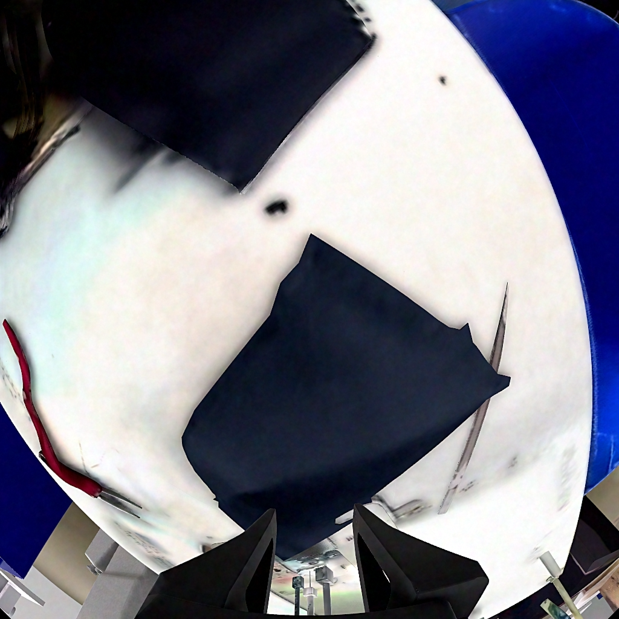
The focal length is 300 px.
The thread snips near (89,483) lie to the gripper's left.
The planar move that aligns the end effector with the red ribbon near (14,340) is 29.0 cm left and 6.4 cm up.
Centering the tool tip on the thin metal awl near (474,425) calls for a sideways translation of 13.6 cm right.
